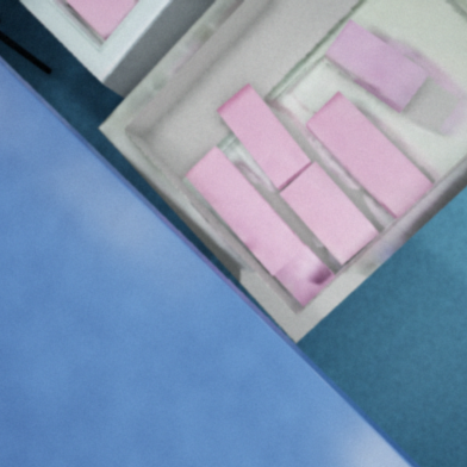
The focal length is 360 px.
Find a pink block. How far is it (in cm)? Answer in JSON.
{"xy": [347, 147], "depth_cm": 48.7}
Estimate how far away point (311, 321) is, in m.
0.468
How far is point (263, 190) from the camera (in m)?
0.525
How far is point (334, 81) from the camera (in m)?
0.511
